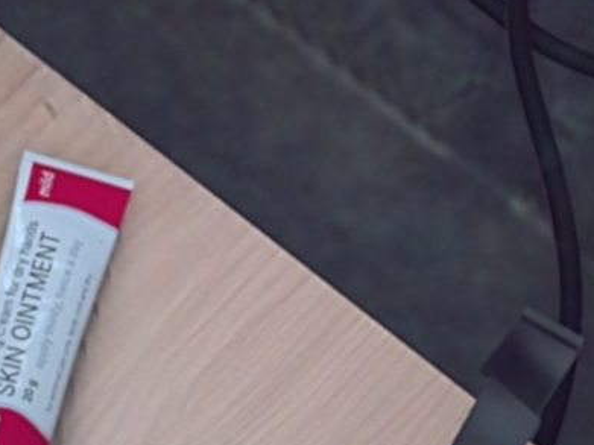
**Question:** If I'm looking through this camera, how far away is the spot at (110,265)?
**Answer:** 1046 mm.

**Question:** How far away does the spot at (108,383) sit from the point where this was shot?
**Answer:** 1030 mm.

**Question:** please estimate depth for the spot at (154,380)
**Answer:** 1031 mm.

**Question:** Work out how far the spot at (280,290) is from the camera's viewpoint.
**Answer:** 1047 mm.

**Question:** The spot at (18,322) from the spot at (474,25), distance?
**Answer:** 794 mm.

**Question:** What is the distance between the spot at (234,368) and the spot at (154,380), measured point to point?
**Answer:** 24 mm.

